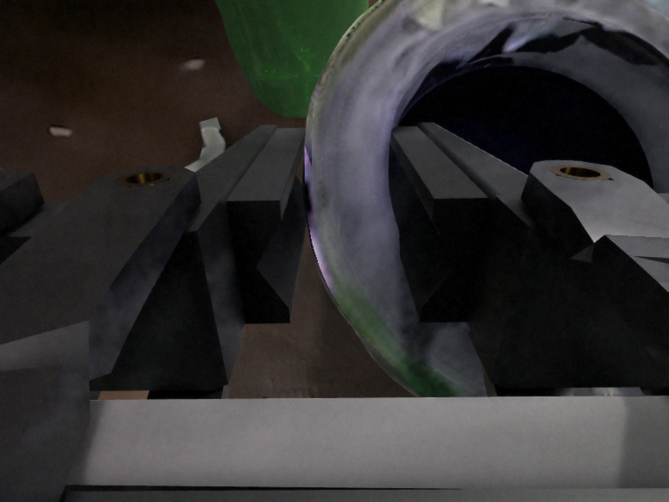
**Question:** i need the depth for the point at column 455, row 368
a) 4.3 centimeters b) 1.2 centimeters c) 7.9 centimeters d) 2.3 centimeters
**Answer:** c)

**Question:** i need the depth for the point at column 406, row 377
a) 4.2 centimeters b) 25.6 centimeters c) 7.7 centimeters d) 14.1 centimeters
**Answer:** c)

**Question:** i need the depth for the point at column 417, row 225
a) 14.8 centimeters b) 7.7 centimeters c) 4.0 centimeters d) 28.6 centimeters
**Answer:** b)

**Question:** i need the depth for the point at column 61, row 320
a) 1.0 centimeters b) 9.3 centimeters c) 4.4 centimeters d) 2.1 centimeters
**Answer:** d)

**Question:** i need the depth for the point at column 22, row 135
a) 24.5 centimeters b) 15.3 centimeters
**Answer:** a)

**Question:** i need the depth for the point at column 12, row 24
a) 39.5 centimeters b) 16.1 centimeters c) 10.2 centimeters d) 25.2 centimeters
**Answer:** d)

